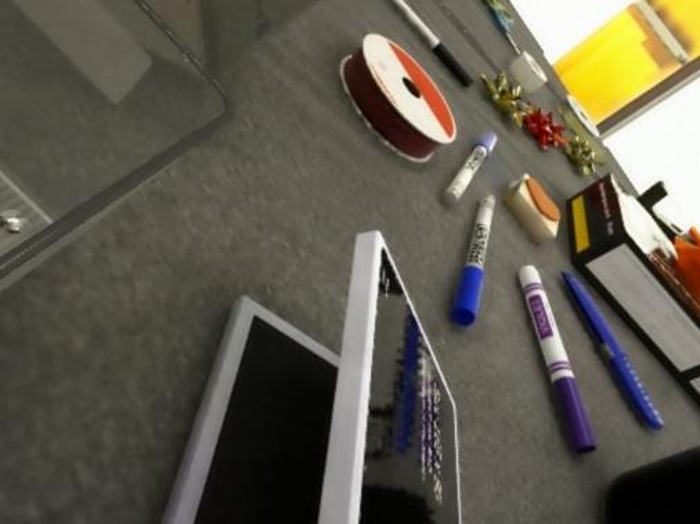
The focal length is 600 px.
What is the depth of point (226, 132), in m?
0.297
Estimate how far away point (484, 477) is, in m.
0.294
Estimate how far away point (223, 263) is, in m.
0.246
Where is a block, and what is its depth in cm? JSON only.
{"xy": [525, 208], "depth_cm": 51.5}
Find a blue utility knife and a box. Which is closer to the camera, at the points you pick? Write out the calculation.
Blue utility knife: at (598, 325), depth ≈ 49.5 cm
Box: at (625, 263), depth ≈ 55.0 cm
Comparison: 49.5 < 55.0
Answer: blue utility knife
